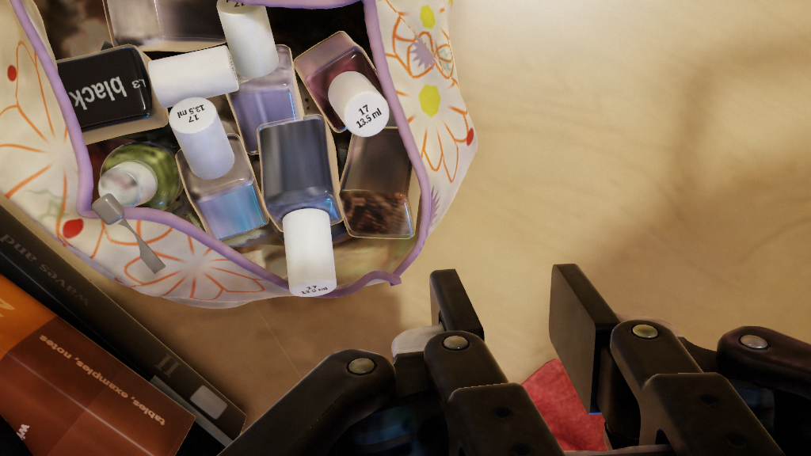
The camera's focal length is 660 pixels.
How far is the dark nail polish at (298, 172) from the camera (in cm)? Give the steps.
True span ≈ 3.0 cm
Endpoints: (261, 176), (338, 168)
Span in the image = √((338 - 261)² + (176 - 168)²) = 77 px
Distance = focal length · true span / span in the image = 660 · 3.0 / 77 = 25.7 cm
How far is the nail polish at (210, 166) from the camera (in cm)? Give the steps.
True span ≈ 2.6 cm
Endpoints: (180, 177), (246, 155)
Span in the image = √((246 - 180)² + (177 - 155)²) = 70 px
Distance = focal length · true span / span in the image = 660 · 2.6 / 70 = 24.5 cm
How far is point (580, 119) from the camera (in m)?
0.32
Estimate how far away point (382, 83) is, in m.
0.23
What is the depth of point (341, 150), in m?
0.26
